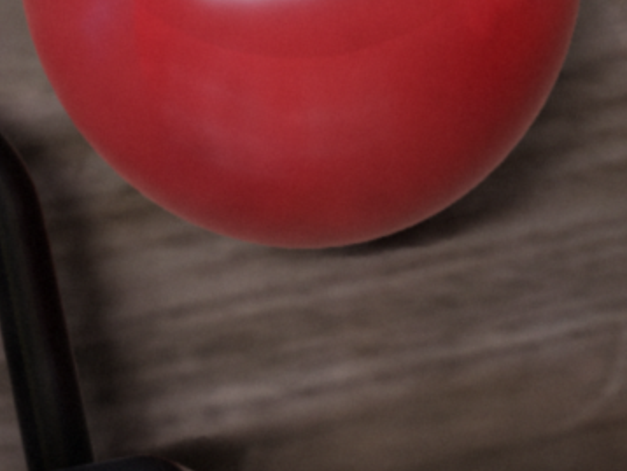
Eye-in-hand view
[request] Find the depth of pixel x=394, y=242.
Options: 73 mm | 103 mm | 145 mm | 205 mm
[reply] 205 mm
[request] Pixel x=160, y=20 and pixel x=494, y=184: distance?
Options: 49 mm | 30 mm | 81 mm
[reply] 81 mm
[request] Quick check: how far is pixel x=279, y=394 from pixel x=13, y=231?
Options: 167 mm | 47 mm | 89 mm
[reply] 47 mm
[request] Between pixel x=615, y=263 and pixel x=394, y=242, what's the distance?
Options: 5 mm | 19 mm | 10 mm | 35 mm
[reply] 35 mm
